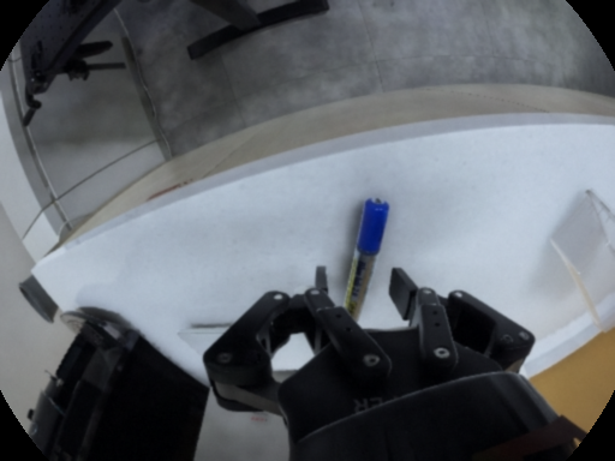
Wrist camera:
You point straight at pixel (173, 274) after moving 0.18 meters to the left and 0.02 meters down.
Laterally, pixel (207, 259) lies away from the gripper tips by 0.13 meters to the left.
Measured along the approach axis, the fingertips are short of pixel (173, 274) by 0.04 meters.
